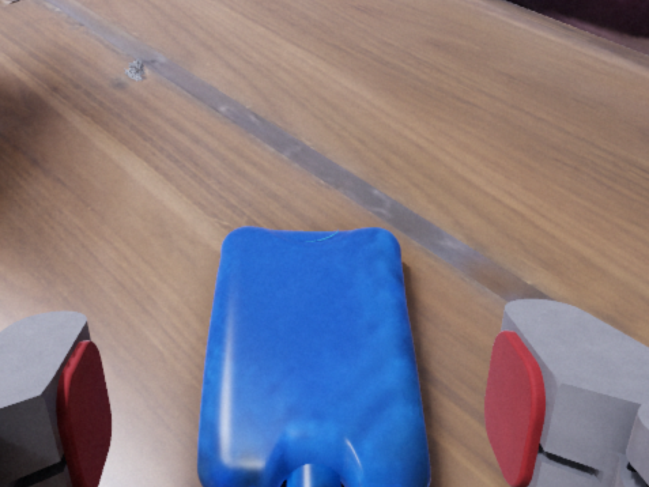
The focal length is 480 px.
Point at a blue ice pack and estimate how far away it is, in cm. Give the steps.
Location: (301, 313)
Edge pixels: (203, 376), (418, 376)
Span in pixels = 418 − 203 = 215 px
True span ≈ 8.6 cm
Depth = focal length × true span ÷ span in pixels = 480 × 8.6 ÷ 215 = 19.2 cm
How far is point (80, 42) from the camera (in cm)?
37.9
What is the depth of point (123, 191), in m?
0.29
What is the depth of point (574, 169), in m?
0.30
